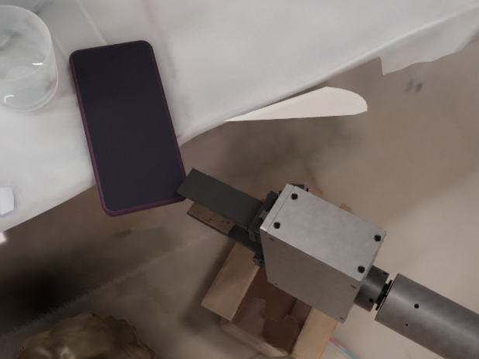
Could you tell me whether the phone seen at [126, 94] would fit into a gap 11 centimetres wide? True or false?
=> True
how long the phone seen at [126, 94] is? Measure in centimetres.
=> Approx. 16.5 centimetres
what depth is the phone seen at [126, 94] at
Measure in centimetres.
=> Approx. 52.1 centimetres
